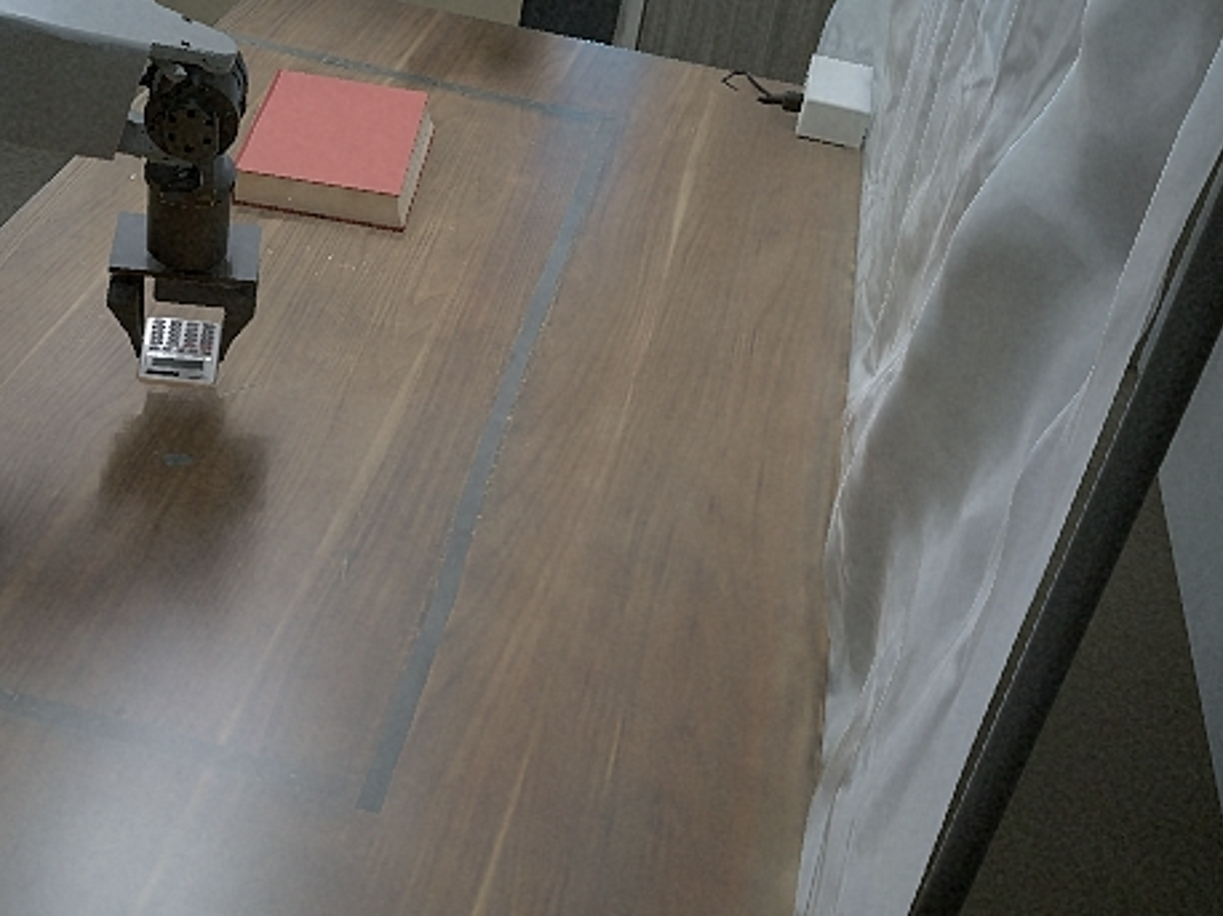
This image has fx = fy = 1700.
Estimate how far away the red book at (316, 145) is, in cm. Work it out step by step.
Actual size ≈ 17.8 cm
Opposite edges: (246, 134), (424, 164)
Size in pixels = √((424 − 246)² + (164 − 134)²) = 181 px
Depth = focal length × actual size / size in pixels = 1700 × 17.8 / 181 = 167.2 cm
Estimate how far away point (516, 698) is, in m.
1.071
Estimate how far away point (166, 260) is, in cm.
117.2
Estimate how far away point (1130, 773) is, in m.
2.378
